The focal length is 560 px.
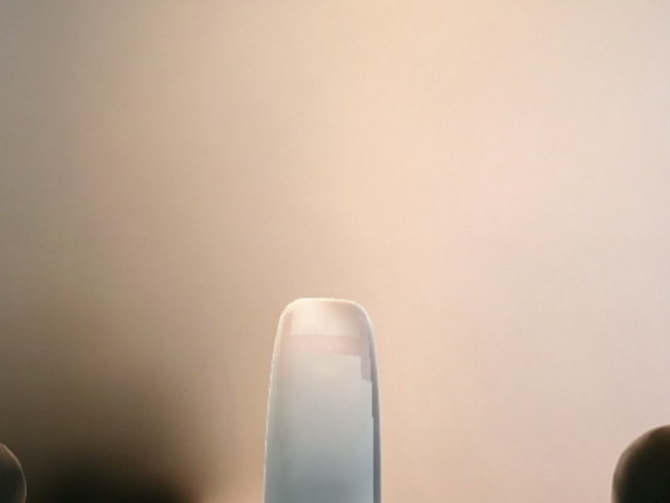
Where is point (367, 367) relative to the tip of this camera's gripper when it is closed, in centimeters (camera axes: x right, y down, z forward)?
(1.0, -0.3, 4.5)

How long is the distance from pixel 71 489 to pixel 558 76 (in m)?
1.17

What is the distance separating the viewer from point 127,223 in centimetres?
113.1

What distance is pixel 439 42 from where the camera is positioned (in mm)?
1074

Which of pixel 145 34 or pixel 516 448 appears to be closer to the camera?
pixel 516 448

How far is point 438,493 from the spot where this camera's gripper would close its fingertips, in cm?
91.4

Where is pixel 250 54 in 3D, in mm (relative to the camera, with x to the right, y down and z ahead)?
(-174, -406, 1158)

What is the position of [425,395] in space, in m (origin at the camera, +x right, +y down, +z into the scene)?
(0.151, 0.240, 0.938)

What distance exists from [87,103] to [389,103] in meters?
0.66

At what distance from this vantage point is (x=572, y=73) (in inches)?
39.61

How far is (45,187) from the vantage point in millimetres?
1193

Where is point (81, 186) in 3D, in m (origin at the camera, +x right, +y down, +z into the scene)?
(-0.532, -0.136, 1.174)

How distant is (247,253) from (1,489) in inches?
39.47

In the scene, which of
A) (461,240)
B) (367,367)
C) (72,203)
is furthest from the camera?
(72,203)

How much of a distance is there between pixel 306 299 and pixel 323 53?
105.7 cm

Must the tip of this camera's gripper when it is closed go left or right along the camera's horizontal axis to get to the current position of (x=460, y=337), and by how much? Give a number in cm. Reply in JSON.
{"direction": "right", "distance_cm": 21.4}

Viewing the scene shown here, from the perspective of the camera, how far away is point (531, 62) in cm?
102.7

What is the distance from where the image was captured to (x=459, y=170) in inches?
39.80

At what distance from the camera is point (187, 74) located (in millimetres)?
1180

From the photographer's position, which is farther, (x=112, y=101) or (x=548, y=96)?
(x=112, y=101)

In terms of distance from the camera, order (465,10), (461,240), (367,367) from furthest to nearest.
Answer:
(465,10)
(461,240)
(367,367)

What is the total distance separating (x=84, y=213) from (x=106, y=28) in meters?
0.43

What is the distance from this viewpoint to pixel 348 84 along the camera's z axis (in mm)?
1095

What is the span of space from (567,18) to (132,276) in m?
0.95

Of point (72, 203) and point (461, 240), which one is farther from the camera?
point (72, 203)

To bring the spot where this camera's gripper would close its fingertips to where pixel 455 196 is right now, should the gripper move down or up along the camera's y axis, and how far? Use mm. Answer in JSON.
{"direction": "up", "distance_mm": 126}

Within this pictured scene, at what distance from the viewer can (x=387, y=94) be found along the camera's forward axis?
42.24 inches
